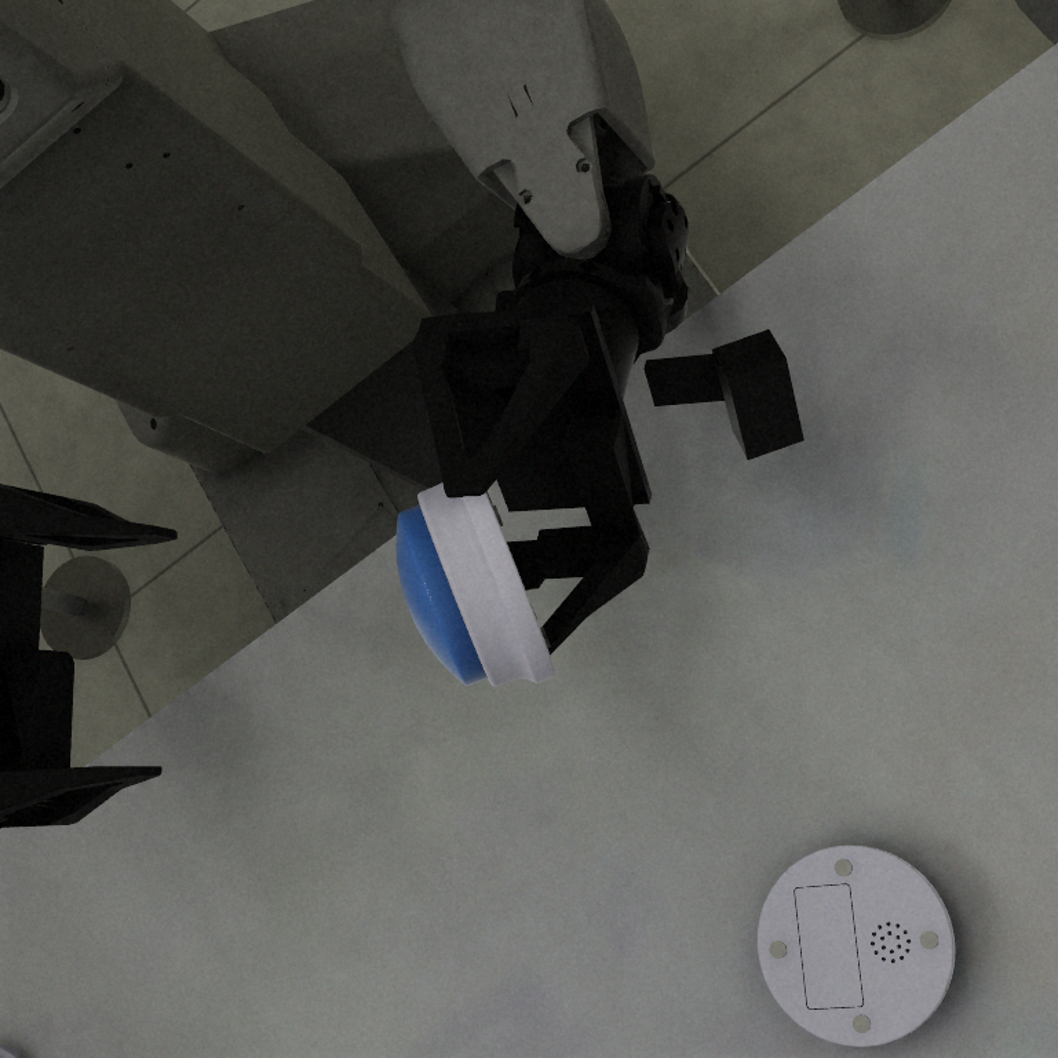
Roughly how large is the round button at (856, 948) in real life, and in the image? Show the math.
True size ≈ 8.7 cm
Edge pixels: (856, 845), (856, 1046)
Size in pixels = 1046 - 845 = 201 px
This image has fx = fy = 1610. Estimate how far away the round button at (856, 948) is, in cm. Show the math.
Depth = focal length · true size / size in pixels = 1610 · 8.7 / 201 = 69.7 cm
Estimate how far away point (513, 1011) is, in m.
0.82
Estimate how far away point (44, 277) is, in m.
0.90
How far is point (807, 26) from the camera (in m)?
1.67
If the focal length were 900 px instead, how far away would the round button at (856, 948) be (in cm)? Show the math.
Depth = focal length · true size / size in pixels = 900 · 8.7 / 201 = 39.0 cm
